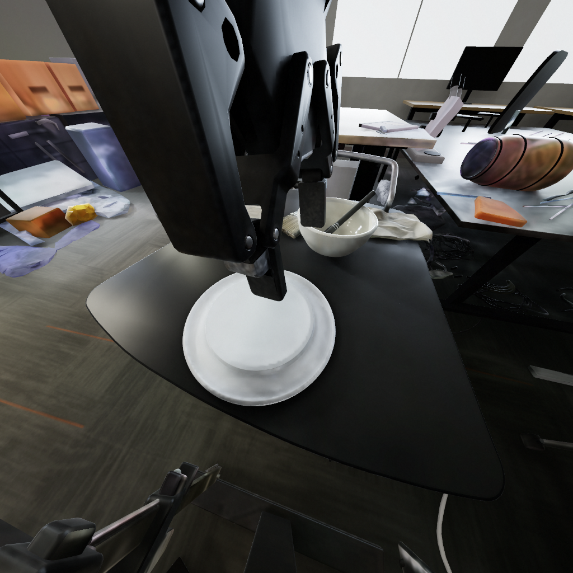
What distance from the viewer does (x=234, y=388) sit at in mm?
187

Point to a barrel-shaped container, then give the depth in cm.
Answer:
(551, 166), 78.8 cm

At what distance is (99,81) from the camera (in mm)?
38

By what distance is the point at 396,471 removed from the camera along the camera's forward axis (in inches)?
5.99

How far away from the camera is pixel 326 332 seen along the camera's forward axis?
9.09 inches

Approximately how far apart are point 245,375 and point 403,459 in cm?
15.8

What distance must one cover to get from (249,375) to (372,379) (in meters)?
0.133

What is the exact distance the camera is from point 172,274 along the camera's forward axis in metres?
0.296

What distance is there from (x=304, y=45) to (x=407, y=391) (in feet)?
0.872

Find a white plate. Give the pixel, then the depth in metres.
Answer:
(243,356), 0.198 metres

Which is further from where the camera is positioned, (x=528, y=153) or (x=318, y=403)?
(x=528, y=153)

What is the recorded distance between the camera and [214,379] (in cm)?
19.2

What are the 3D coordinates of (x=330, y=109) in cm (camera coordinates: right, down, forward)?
(2.3, -9.3, 9.6)

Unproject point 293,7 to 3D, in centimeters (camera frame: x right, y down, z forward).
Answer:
(0.2, -9.1, 5.9)

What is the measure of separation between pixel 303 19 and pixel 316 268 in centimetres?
25.9

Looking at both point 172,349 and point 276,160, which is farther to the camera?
point 172,349

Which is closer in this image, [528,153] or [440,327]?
[440,327]

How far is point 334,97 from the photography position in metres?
0.118

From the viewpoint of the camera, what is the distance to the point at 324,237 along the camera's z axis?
0.886 ft
